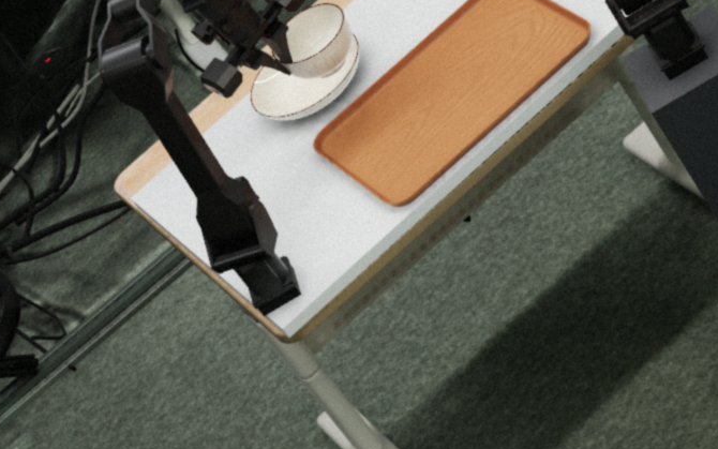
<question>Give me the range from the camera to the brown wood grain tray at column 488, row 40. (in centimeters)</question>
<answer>Depth: 371 cm.</answer>
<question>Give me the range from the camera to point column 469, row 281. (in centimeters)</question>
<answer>Depth: 443 cm.</answer>
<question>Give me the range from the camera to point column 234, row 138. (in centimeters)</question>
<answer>Depth: 387 cm.</answer>
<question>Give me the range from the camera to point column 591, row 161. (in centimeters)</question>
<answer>Depth: 449 cm.</answer>
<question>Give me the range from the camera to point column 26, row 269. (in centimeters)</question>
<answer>Depth: 513 cm.</answer>
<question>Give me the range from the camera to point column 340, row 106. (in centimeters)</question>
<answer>Depth: 379 cm.</answer>
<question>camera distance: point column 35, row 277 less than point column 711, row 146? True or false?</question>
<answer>False</answer>
